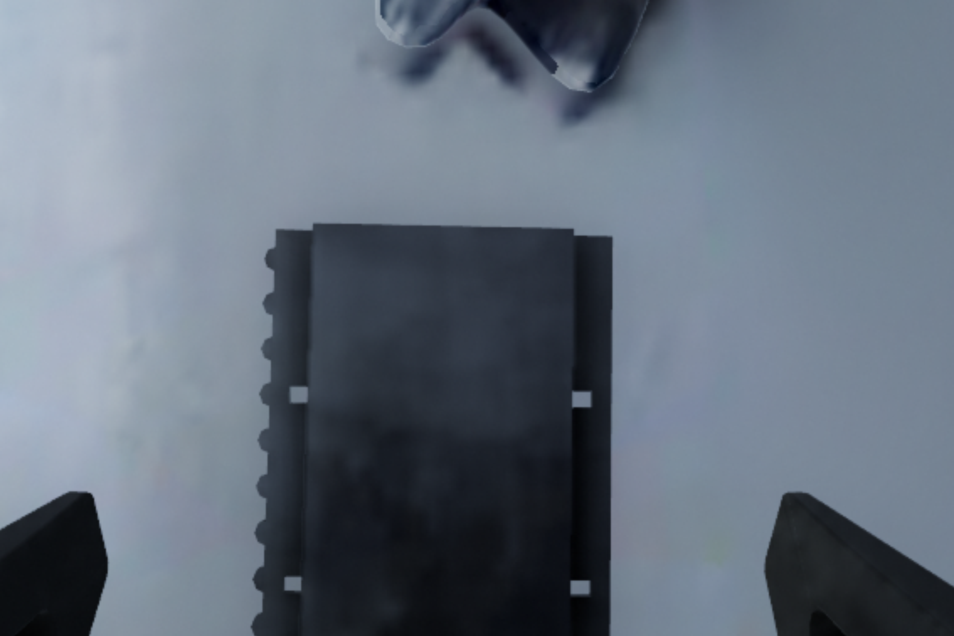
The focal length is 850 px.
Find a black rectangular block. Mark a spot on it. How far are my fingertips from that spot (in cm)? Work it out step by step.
Where the fingertips would meet: pixel (438, 528), depth ≈ 11.4 cm
Black rectangular block: pixel (421, 557), depth ≈ 15.9 cm
Forward = object depth − fingertip depth = 15.9 − 11.4 = 4.5 cm
Right of the fingertips ≈ -0.5 cm
Down from the fingertips ≈ 1.8 cm
Straight-line distance = √(forward² + right² + down²) = √(4.5² + (-0.5)² + 1.8²) = 4.9 cm
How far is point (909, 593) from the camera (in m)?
0.082
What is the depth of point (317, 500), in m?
0.159
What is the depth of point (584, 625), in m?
0.167
